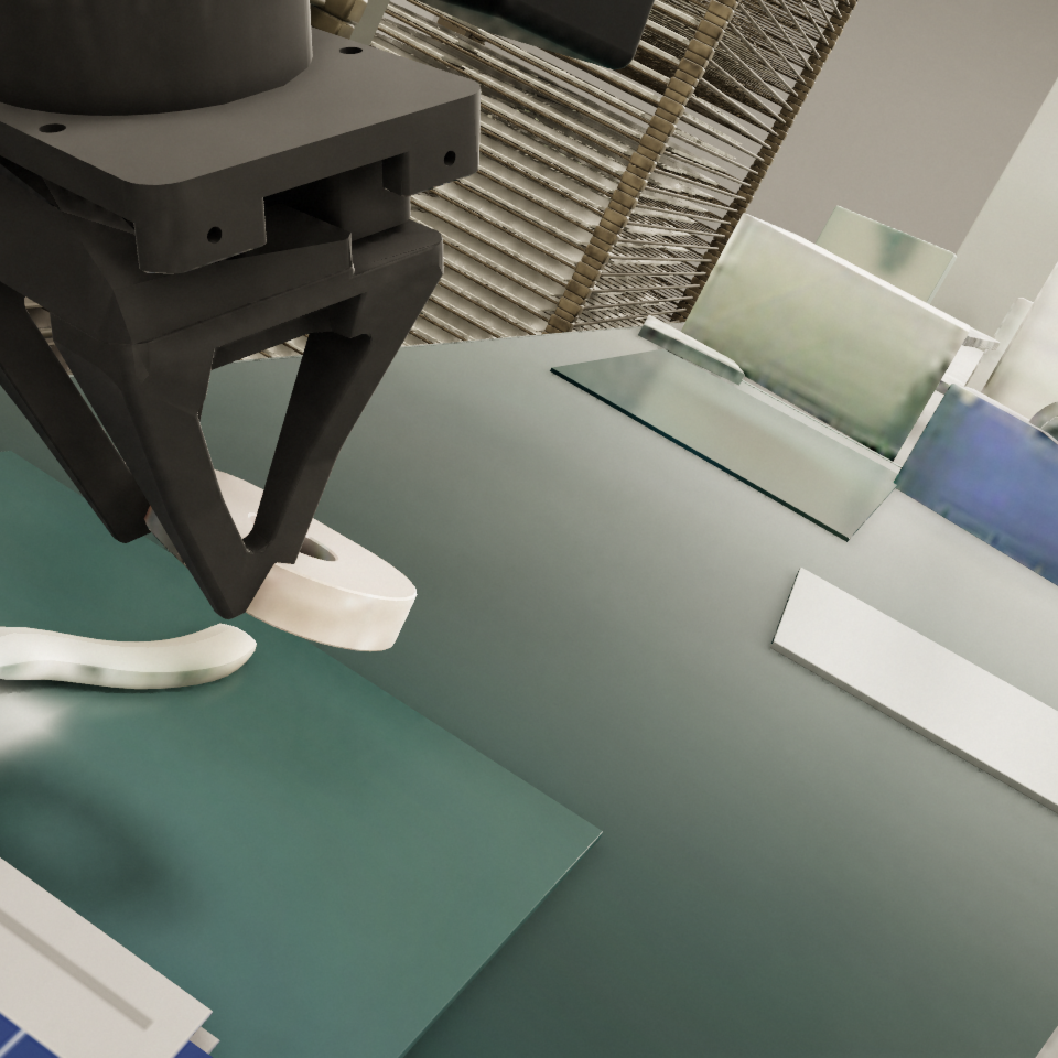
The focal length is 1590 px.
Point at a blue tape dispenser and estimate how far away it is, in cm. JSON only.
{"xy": [991, 461], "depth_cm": 135.6}
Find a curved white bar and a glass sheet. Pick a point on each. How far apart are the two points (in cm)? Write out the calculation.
Curved white bar: pixel (120, 658), depth ≈ 40.8 cm
Glass sheet: pixel (743, 444), depth ≈ 121.5 cm
Gap across the image ≈ 31.8 cm
Depth gap = 121.5 - 40.8 = 80.7 cm
Distance = √(gap across the image² + depth gap²) = √(31.8² + 80.7²) = 86.7 cm
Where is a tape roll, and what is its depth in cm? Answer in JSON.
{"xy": [311, 605], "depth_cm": 30.4}
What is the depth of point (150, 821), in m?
0.361
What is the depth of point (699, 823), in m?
0.517
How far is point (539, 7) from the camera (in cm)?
29.1
